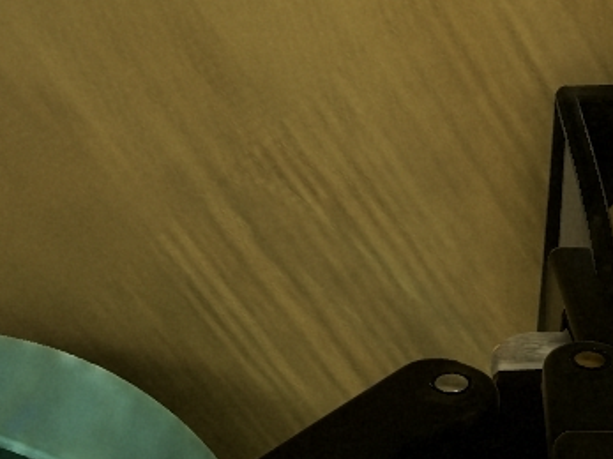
The distance from the surface at (592, 456) to the surface at (506, 253) is 0.134 m.
The camera is separated from the surface at (410, 189) by 0.223 m.
The scene depth at the surface at (368, 375) is 0.244 m.
The surface at (177, 408) lies at a distance from the surface at (410, 189) of about 0.084 m.
The depth of the surface at (474, 69) is 0.211 m.
From the lens, the surface at (592, 456) is about 0.096 m away.
Straight-line distance, the surface at (368, 375) to the surface at (529, 147): 0.071 m.
The surface at (506, 253) has a depth from the camera of 0.228 m.
